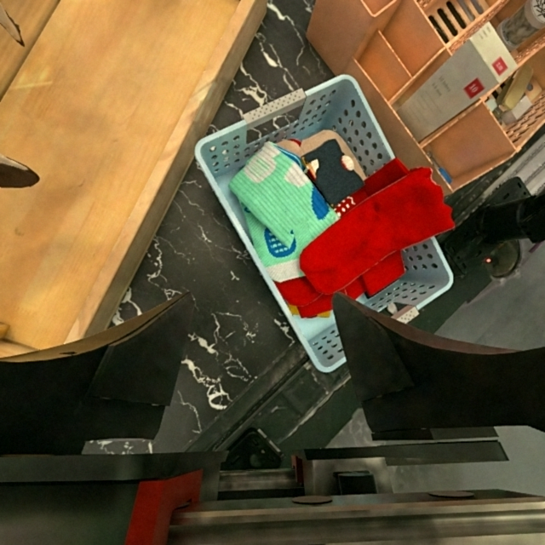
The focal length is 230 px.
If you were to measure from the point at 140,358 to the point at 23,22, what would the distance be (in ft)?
1.44

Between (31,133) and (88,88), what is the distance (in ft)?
0.29

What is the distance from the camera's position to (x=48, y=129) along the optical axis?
282mm

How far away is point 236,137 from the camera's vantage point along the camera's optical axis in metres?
0.33

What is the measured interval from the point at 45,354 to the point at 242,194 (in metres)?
0.26

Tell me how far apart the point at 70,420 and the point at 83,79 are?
0.41 metres

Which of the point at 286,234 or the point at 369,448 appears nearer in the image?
the point at 369,448

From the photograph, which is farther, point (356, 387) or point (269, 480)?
point (356, 387)

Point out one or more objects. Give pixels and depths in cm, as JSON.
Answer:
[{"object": "dark grey sock", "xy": [327, 166], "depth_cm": 28.5}, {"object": "blue plastic basket", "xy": [341, 93], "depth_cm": 28.5}, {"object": "mint green socks", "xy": [287, 216], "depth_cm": 28.6}, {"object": "red socks", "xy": [425, 211], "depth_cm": 25.5}]

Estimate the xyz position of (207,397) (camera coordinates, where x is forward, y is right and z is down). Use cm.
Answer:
(31.8, -9.1, 17.4)

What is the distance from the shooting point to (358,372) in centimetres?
11.7

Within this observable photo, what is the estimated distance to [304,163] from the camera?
0.909 feet

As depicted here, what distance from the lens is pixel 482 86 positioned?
255 mm

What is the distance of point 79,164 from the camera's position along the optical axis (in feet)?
0.94

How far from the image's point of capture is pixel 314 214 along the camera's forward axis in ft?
0.95

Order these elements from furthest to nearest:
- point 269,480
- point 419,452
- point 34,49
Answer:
point 34,49 → point 269,480 → point 419,452

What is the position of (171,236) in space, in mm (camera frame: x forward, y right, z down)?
(312, -138, -49)

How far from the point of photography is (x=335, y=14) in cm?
29.6
